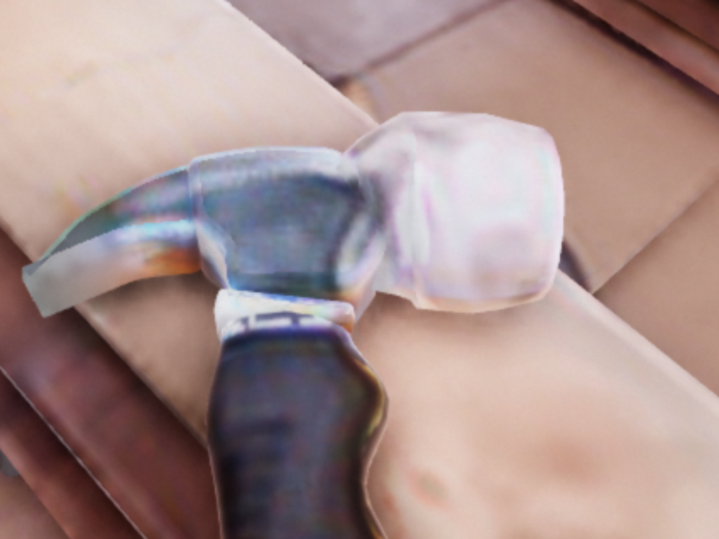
What's nearer the camera in this picture, the spot at <173, 48> or the spot at <486, 445>? Format: JSON
=> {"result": "spot at <486, 445>"}
camera to the spot at <440, 445> distance pls
Give it in cm. Format: JSON
=> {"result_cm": 17.8}
Depth of the spot at <577, 239> minus depth of the spot at <175, 208>? Give it in cm. Format: JSON
=> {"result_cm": 6.3}
Depth of the spot at <476, 379> from the viewer? Give it in cm. Format: JSON
=> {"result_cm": 18.6}
